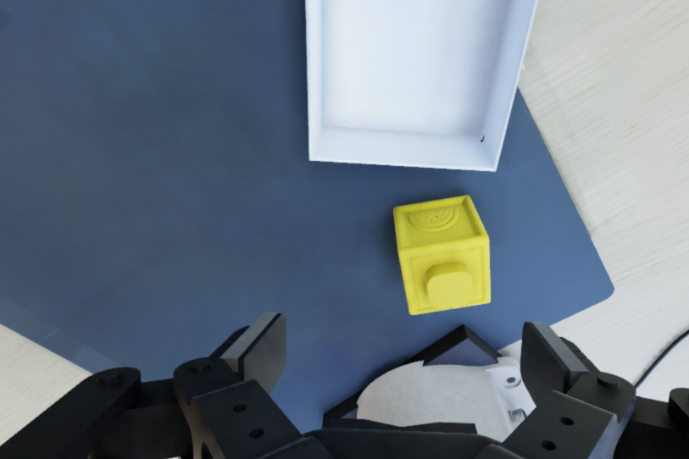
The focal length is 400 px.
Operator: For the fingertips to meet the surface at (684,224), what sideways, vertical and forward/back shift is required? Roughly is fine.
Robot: 0.21 meters to the right / 0.02 meters up / 0.15 meters forward
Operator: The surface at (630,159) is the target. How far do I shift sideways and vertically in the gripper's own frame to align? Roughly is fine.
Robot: 0.15 meters to the right / 0.07 meters up
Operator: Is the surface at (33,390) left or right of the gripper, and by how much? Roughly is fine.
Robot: 0.32 meters to the left
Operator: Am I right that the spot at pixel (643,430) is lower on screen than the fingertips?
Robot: yes
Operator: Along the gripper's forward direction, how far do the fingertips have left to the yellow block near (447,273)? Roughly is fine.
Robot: roughly 0.07 meters
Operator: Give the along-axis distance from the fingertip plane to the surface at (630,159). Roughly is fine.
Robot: roughly 0.13 meters
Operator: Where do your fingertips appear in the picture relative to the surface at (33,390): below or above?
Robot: above
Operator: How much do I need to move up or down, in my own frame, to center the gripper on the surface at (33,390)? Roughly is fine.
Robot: 0.13 meters down
